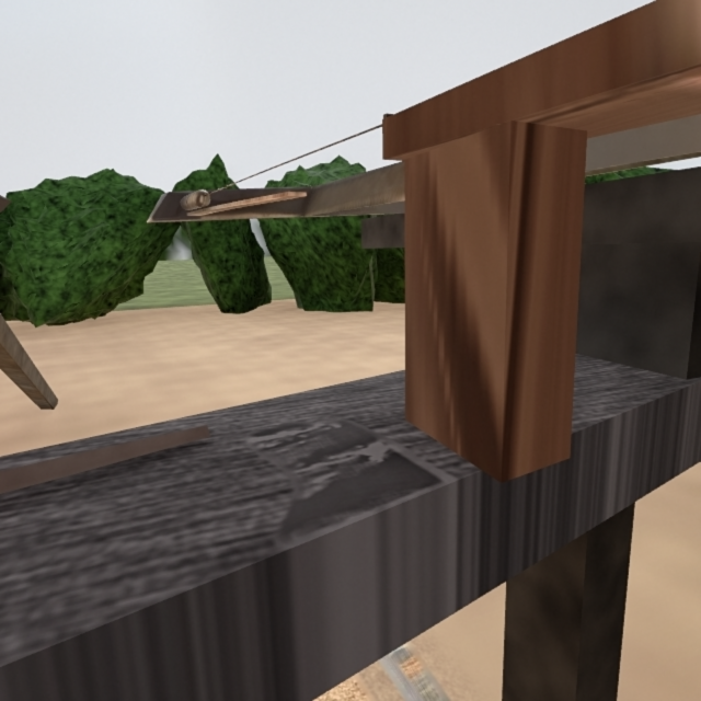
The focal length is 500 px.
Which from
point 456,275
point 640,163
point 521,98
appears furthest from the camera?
point 640,163

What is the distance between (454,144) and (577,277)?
0.073 m

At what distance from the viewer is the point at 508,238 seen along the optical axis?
177 millimetres

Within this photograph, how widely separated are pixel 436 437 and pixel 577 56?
0.525ft

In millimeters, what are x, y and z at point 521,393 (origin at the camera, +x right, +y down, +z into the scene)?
(66, 17, 194)

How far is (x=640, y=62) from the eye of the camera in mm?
131

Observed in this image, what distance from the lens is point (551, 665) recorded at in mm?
416

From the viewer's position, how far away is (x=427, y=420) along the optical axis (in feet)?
0.808

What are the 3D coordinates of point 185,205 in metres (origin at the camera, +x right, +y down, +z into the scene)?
(-0.201, -0.177, 0.613)

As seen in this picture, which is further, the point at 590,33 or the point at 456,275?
the point at 456,275

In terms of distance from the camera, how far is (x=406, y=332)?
10.17 inches

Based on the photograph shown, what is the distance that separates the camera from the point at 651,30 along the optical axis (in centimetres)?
12.7

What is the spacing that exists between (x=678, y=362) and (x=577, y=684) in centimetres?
26.9

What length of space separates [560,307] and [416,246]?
0.074 metres

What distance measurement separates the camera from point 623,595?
42.4cm

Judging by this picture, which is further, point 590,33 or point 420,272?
point 420,272

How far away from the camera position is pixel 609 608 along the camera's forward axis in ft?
1.353

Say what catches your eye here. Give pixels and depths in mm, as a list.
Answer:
- small brown wooden block [512, 394]: 191 mm
